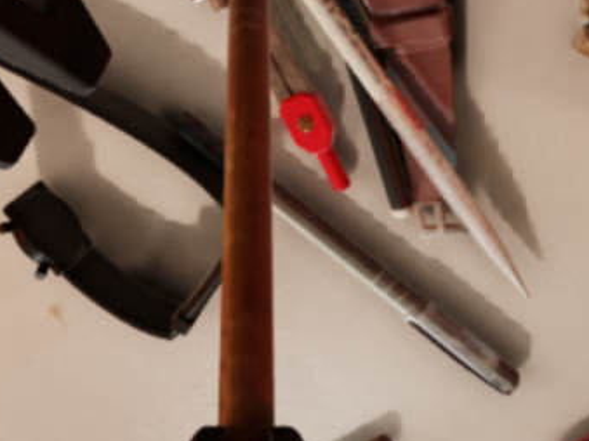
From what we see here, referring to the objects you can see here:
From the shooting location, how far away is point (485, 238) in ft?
0.96

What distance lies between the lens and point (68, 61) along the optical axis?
16.3 cm

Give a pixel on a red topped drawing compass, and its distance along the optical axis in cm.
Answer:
(306, 111), 29.2 cm

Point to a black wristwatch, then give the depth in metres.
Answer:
(37, 219), 0.323 metres

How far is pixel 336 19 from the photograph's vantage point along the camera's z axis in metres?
0.27

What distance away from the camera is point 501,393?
0.32 metres

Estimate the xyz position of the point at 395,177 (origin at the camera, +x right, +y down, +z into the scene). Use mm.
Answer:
(33, -14, 294)

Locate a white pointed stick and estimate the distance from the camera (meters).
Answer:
(365, 59), 0.271 meters

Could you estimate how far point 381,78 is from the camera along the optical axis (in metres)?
0.27

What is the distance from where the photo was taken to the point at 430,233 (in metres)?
0.30

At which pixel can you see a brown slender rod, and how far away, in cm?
[242,278], 12.5 cm

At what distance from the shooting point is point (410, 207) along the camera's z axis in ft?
0.98

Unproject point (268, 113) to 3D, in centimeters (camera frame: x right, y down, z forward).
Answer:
(-0.4, -1.7, 14.3)

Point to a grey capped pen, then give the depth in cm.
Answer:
(334, 243), 31.0 cm

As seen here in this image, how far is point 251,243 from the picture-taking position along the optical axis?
12.8 centimetres
